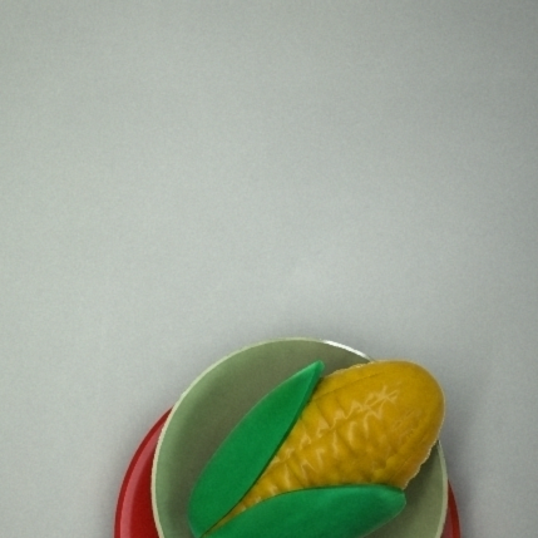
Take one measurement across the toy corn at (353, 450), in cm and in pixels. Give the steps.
Physical size ≈ 5.6 cm
Edge pixels: (216, 450), (429, 450)
Size in pixels = 429 − 216 = 213 px
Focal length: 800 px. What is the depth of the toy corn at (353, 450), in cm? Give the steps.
Distance from the camera = focal length × physical size ÷ size in pixels = 800 × 5.6 ÷ 213 = 21.0 cm
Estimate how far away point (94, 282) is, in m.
0.307
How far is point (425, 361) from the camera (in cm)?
27.1
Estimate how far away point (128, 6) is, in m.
0.375
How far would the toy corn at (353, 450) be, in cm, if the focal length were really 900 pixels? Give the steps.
Distance from the camera = focal length × physical size ÷ size in pixels = 900 × 5.6 ÷ 213 = 23.7 cm
